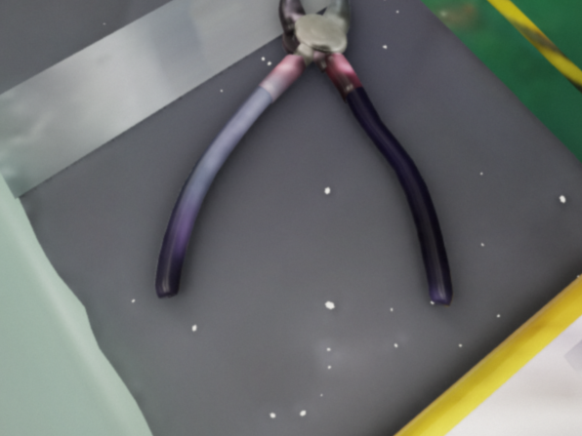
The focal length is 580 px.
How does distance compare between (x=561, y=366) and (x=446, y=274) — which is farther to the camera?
(x=446, y=274)

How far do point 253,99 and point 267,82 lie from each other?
1.1 centimetres

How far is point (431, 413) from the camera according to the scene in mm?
198

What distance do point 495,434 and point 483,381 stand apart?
1.7cm

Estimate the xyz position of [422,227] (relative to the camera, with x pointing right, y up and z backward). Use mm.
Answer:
(55, -4, -237)

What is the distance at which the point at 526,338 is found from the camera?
202 millimetres

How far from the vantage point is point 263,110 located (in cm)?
26.2

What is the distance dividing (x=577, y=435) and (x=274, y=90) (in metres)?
0.18

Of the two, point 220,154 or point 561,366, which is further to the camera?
point 220,154

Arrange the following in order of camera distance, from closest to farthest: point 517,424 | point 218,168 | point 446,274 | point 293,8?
point 517,424 < point 446,274 < point 218,168 < point 293,8

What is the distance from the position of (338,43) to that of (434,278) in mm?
119

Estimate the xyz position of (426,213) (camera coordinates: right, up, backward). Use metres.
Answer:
(0.057, 0.002, -0.238)

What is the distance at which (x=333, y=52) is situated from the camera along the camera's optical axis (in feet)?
0.88

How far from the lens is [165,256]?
0.23 meters

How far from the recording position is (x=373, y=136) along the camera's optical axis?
0.833ft

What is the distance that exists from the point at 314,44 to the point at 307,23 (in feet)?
0.04

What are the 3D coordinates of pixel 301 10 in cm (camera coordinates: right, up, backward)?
(0.5, 10.1, -27.6)

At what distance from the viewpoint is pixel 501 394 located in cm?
19.1

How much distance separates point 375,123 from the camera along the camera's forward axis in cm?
25.3

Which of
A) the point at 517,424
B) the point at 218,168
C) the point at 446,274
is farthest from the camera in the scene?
the point at 218,168

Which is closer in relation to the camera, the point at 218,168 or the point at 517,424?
the point at 517,424

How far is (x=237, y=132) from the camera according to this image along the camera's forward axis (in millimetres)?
253

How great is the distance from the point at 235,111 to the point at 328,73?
0.05m
